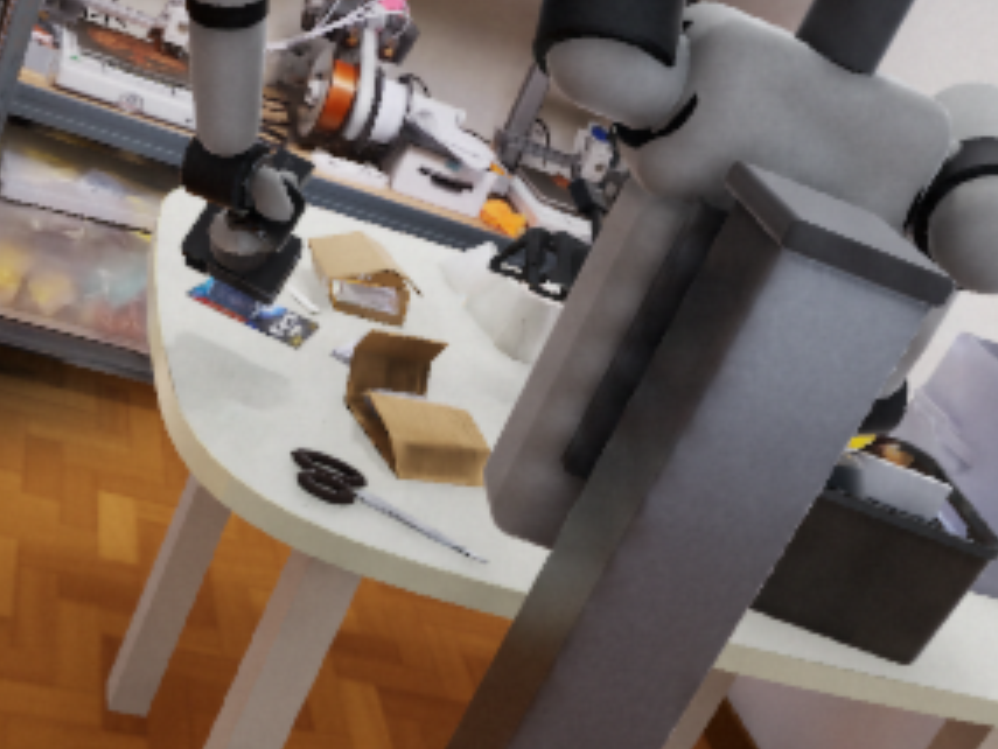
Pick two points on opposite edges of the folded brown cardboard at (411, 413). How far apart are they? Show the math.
Actual span ≈ 17.6 cm
Endpoints: (376, 329), (440, 482)
Apparent span = sqrt((440 - 376)^2 + (482 - 329)^2) = 166 px
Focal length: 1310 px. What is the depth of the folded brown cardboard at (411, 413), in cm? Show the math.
Distance = focal length * actual span / apparent span = 1310 * 17.6 / 166 = 138.9 cm
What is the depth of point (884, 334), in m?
0.777
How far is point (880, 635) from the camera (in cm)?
130.5
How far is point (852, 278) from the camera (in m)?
0.763
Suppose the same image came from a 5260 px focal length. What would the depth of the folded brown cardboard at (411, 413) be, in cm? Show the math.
Distance = focal length * actual span / apparent span = 5260 * 17.6 / 166 = 557.7 cm
